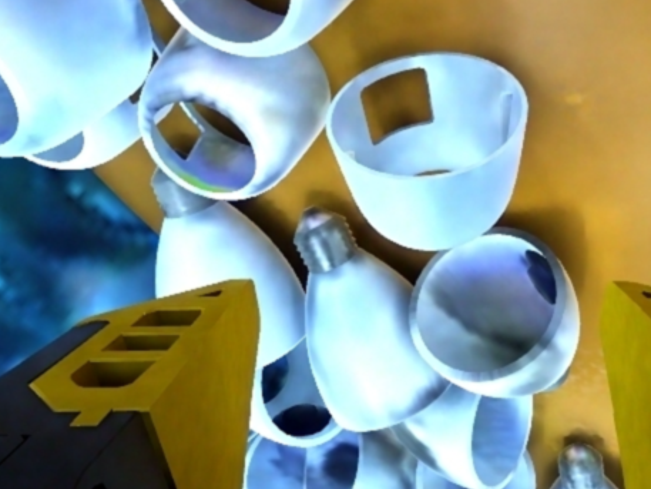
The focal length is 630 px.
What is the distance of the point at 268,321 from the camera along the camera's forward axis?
0.950 feet

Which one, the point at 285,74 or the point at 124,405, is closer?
the point at 124,405

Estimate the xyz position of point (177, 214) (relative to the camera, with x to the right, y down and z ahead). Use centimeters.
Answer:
(-6.4, -1.3, 28.8)

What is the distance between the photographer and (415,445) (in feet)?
1.04

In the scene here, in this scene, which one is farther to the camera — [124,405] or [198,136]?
[198,136]

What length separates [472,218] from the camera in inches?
8.06

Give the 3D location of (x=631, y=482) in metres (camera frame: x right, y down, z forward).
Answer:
(0.060, 0.047, 0.118)

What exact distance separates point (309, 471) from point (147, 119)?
27.1cm

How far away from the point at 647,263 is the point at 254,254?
0.577 ft

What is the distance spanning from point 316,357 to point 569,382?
0.487ft

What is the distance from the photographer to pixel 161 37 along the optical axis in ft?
0.85

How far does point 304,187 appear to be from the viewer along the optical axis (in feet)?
0.97

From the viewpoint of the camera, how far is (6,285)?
0.29 meters

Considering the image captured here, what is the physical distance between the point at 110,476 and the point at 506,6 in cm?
19.0

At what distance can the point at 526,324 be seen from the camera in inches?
12.07

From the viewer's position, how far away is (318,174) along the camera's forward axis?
0.940ft

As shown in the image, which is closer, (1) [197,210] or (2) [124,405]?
(2) [124,405]
